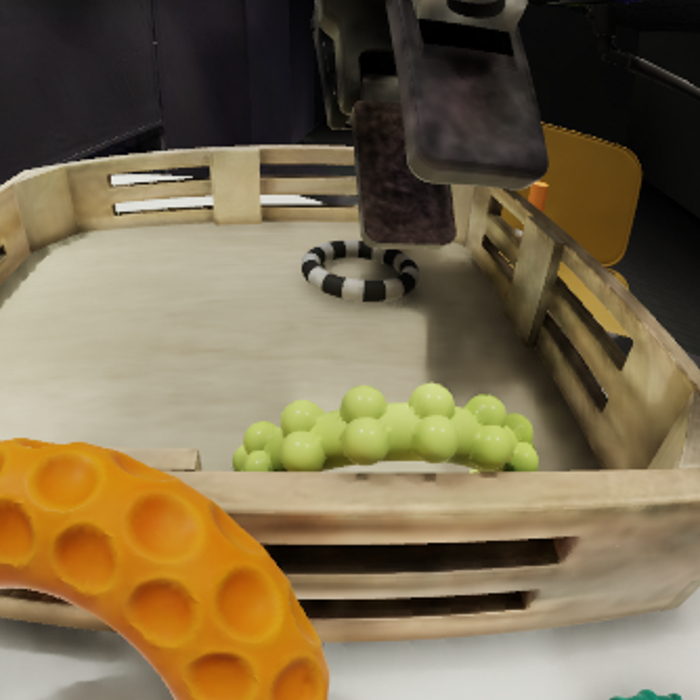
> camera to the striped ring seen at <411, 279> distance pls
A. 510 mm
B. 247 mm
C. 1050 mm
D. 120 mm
B
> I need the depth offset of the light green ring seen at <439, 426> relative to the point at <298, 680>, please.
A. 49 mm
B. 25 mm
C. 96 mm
B
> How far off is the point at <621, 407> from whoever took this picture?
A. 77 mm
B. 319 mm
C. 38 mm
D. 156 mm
D
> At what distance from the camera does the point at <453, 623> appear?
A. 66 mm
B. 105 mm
B
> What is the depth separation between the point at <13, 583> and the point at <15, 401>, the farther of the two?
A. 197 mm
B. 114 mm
B
